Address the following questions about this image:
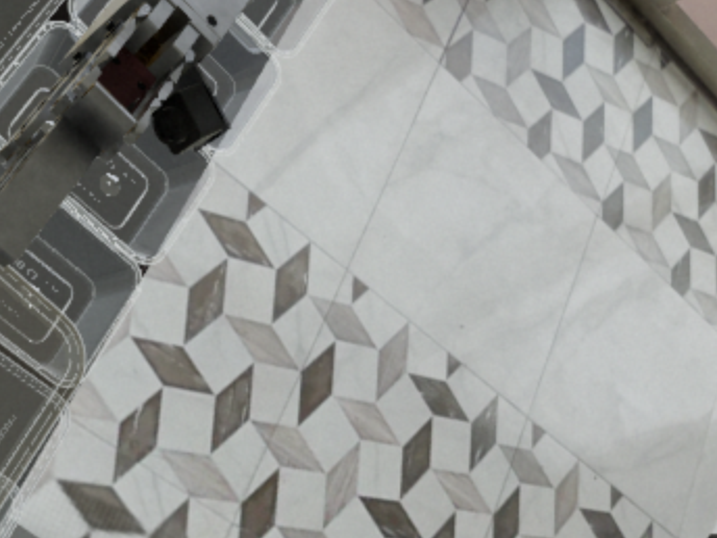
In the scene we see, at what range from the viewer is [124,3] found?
0.497 m

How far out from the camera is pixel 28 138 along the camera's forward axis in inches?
18.62

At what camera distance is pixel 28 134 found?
1.554ft

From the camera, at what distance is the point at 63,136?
0.449 m
